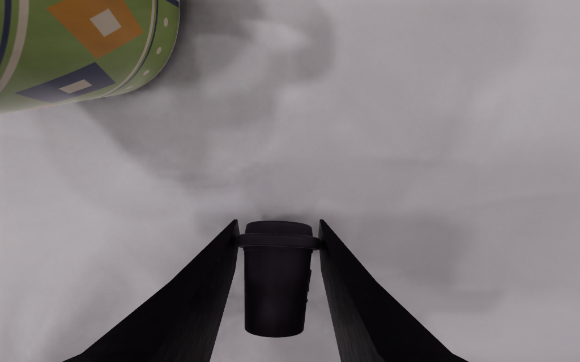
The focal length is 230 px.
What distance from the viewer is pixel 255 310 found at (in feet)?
0.28

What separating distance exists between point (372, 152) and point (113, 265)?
16.0 centimetres

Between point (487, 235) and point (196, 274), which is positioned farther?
point (487, 235)

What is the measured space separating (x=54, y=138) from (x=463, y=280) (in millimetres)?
241

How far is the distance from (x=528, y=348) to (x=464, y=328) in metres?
0.06

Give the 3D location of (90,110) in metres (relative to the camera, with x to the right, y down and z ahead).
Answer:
(-0.093, -0.033, 0.108)

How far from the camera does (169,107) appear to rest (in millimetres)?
107

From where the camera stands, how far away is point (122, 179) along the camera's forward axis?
0.12 meters

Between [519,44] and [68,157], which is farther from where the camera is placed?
[68,157]

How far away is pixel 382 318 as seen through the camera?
5.9cm

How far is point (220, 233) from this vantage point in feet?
0.30

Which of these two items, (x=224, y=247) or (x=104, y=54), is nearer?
(x=104, y=54)

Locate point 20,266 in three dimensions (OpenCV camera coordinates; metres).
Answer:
(-0.170, 0.054, 0.145)

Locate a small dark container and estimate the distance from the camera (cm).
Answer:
[274,283], 8.4 cm

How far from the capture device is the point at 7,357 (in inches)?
6.57

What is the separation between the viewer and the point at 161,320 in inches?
2.28

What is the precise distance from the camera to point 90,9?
5.1 cm

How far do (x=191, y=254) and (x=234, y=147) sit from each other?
0.244 feet
